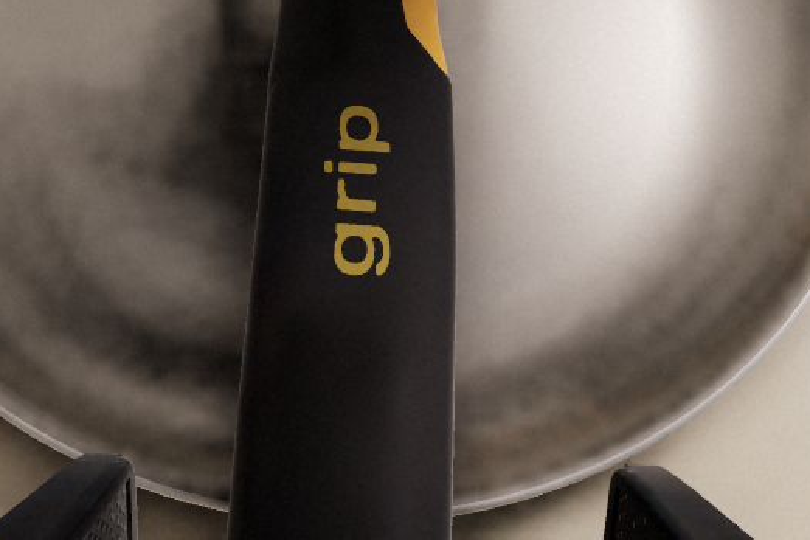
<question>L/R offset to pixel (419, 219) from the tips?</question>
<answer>7 mm right</answer>
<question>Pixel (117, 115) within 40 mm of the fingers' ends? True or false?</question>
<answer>false</answer>
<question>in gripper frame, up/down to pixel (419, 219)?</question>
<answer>28 mm up</answer>
